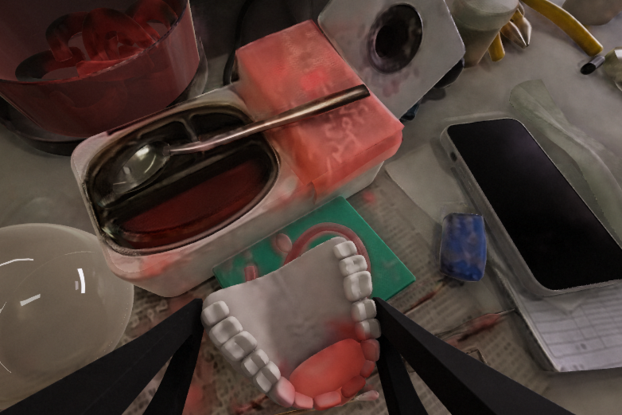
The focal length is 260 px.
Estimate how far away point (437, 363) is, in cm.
6.5
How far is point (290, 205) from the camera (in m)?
0.157
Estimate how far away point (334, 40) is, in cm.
18.4
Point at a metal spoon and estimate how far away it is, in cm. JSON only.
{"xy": [148, 172], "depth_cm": 16.9}
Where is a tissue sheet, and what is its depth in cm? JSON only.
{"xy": [618, 202], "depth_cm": 18.6}
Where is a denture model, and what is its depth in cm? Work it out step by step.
Pixel: (305, 362)
Edges: (233, 369), (375, 304)
Span in pixels = √((375 - 233)² + (369 - 304)²) = 156 px
Actual span ≈ 6.2 cm
Depth = focal length × actual span / span in pixels = 260 × 6.2 / 156 = 10.3 cm
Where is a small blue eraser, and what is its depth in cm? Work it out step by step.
Pixel: (456, 229)
Edges: (460, 280), (467, 213)
Span in pixels = √((467 - 460)² + (280 - 213)²) = 67 px
Actual span ≈ 4.8 cm
Depth = focal length × actual span / span in pixels = 260 × 4.8 / 67 = 18.6 cm
